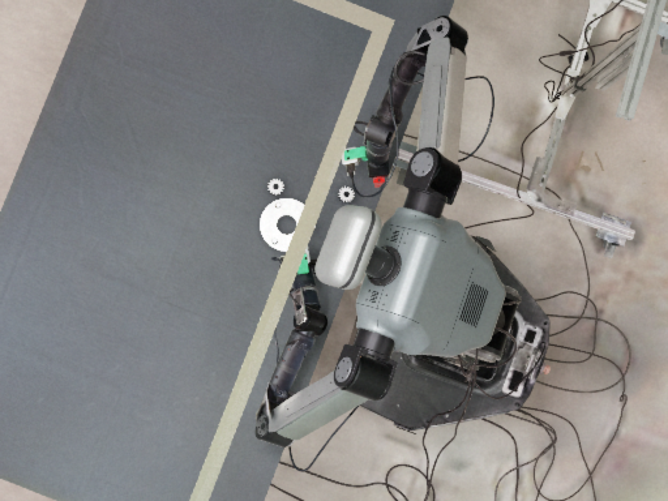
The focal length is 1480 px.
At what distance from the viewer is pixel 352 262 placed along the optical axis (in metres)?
3.160

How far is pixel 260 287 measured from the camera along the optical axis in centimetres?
378.7

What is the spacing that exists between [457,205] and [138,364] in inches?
55.83

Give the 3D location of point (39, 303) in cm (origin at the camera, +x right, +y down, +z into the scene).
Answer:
(-74.4, 13.4, 373.9)

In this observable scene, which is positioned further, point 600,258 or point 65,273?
point 600,258

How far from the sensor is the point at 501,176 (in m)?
4.780

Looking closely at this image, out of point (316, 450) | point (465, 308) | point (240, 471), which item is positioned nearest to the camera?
point (465, 308)

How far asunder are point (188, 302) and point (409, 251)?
2.391 ft

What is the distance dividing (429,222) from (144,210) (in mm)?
840

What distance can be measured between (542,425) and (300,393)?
4.736ft

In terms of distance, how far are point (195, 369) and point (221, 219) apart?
1.276 feet

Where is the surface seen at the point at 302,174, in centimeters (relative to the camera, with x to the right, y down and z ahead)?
(-8.3, -19.7, 382.3)

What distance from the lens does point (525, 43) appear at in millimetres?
4828

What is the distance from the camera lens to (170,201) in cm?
379.0

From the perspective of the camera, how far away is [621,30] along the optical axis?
485.8 cm

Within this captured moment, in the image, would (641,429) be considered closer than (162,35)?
No

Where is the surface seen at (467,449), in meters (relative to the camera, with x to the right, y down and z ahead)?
(0.424, 0.631, 4.687)

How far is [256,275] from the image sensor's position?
3.789 m

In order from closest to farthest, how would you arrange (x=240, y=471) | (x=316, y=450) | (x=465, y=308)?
(x=465, y=308) < (x=240, y=471) < (x=316, y=450)

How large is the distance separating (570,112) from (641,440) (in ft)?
3.544

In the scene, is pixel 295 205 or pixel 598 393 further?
pixel 598 393

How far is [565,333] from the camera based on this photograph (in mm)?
4747

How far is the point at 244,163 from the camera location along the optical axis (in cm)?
381.4
